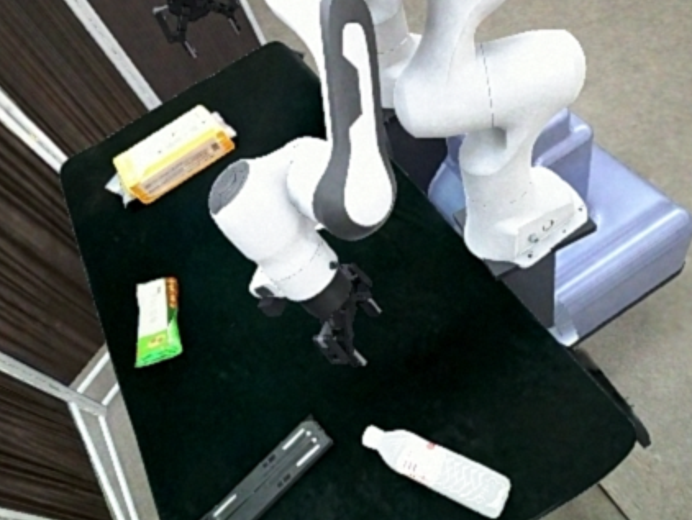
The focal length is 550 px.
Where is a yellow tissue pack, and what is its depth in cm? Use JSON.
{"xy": [197, 146], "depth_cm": 131.2}
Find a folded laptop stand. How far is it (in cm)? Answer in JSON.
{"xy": [286, 460], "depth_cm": 90.2}
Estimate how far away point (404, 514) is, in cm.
82.6
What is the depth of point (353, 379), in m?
0.961
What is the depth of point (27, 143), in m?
1.459
